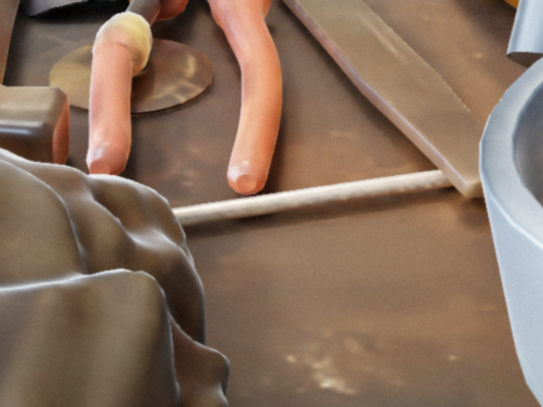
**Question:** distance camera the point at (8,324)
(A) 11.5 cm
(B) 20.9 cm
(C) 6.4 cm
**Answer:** B

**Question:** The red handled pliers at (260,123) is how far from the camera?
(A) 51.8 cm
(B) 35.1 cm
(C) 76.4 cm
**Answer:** B

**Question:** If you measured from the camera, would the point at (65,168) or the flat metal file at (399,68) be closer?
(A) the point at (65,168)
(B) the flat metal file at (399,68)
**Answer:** A

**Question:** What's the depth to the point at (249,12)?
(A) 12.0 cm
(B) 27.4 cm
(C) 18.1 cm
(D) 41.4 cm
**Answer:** D

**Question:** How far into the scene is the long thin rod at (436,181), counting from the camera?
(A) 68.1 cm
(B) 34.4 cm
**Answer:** B

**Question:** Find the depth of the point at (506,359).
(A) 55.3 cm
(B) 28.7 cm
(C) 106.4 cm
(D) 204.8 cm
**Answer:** B

